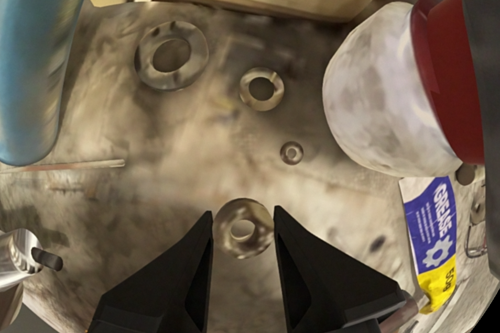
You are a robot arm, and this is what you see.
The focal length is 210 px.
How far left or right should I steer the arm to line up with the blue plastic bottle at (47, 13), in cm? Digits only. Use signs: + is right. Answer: -11.6
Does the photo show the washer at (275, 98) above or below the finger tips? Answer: above
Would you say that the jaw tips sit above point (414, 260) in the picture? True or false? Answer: true
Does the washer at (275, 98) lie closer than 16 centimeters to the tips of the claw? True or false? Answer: true
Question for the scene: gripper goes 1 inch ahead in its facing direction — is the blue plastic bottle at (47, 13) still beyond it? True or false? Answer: false
